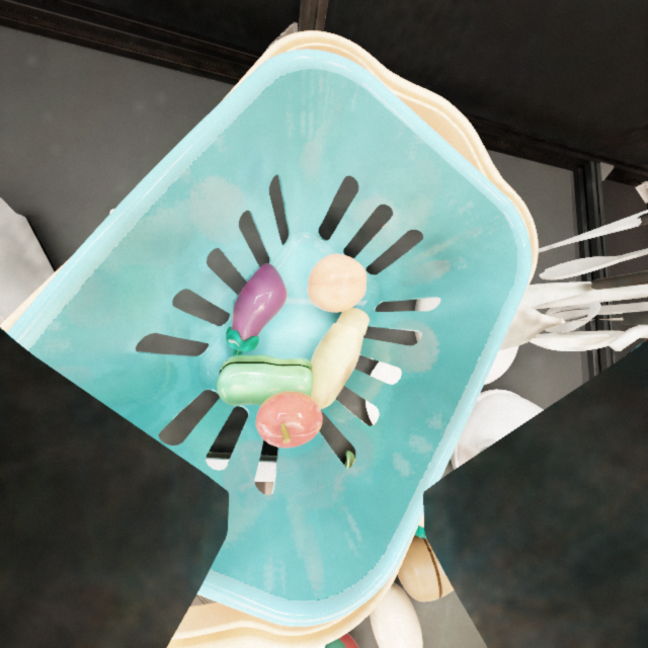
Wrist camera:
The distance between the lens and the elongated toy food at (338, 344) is 187mm.
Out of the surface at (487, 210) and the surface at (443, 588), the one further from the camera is the surface at (443, 588).
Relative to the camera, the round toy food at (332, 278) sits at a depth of 180mm.
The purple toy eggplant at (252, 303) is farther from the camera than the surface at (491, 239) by 36mm.
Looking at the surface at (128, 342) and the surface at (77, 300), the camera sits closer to the surface at (77, 300).
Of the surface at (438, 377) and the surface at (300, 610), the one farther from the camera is the surface at (438, 377).
